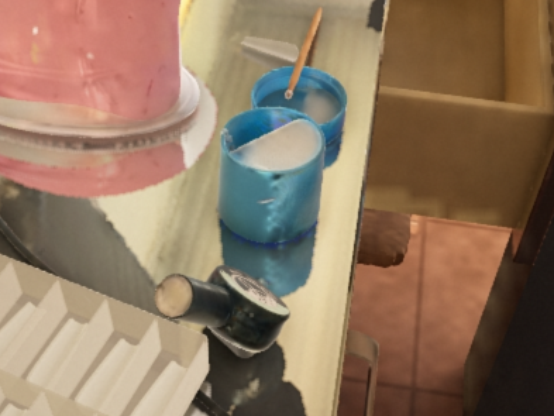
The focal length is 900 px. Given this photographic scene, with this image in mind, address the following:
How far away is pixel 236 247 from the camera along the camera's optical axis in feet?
1.618

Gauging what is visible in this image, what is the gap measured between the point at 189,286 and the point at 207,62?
0.846 feet

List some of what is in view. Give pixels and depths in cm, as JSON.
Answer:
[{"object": "wooden manicure stick", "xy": [316, 23], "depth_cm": 61.5}, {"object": "blue gel jar", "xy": [278, 185], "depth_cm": 46.4}, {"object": "black nail polish bottle", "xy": [261, 309], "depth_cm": 41.5}]

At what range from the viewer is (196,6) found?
0.643m

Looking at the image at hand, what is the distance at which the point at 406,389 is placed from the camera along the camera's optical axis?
139.9 cm

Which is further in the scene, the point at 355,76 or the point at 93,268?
the point at 355,76

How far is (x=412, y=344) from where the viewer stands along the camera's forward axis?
1457 mm

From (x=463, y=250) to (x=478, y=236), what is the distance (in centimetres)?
4.7

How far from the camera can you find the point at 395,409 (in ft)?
4.507

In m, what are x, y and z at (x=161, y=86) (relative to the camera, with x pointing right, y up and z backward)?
(-0.068, 0.071, -0.536)

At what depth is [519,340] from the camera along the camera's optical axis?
1135 mm

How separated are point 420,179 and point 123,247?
0.335 metres

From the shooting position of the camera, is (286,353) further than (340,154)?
No

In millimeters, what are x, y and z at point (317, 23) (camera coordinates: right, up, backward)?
(28, 125, -618)

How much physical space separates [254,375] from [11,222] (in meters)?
0.166

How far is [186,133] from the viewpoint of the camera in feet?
1.817

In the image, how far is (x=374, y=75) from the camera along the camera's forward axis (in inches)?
23.56

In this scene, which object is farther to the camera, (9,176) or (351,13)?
(351,13)
